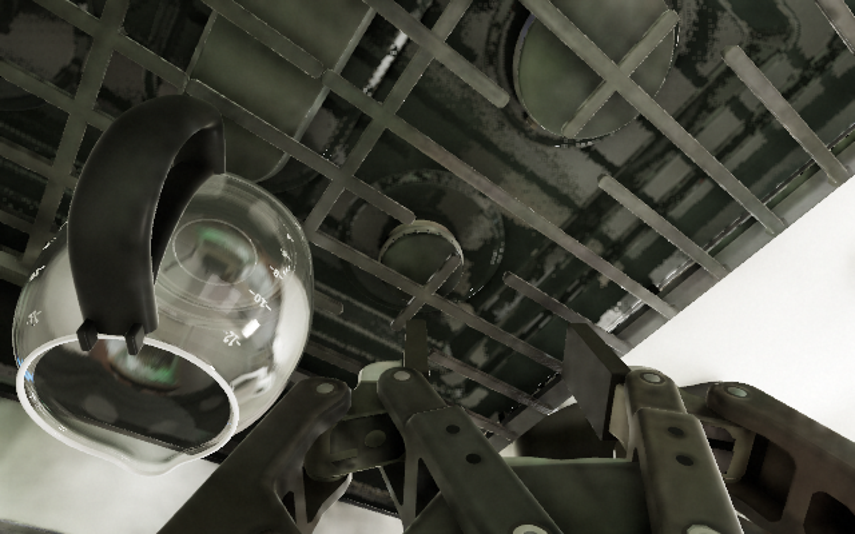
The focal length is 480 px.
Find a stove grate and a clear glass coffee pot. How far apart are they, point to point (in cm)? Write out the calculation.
Stove grate: at (432, 42), depth ≈ 27.3 cm
Clear glass coffee pot: at (213, 317), depth ≈ 22.4 cm
Offset in the image plane ≈ 18.4 cm
Depth offset = 27.3 - 22.4 = 4.9 cm
Total distance = √(offset in the image plane² + depth offset²) = √(18.4² + 4.9²) = 19.0 cm
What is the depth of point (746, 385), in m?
0.120
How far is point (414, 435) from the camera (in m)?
0.095
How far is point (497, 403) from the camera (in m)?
0.512
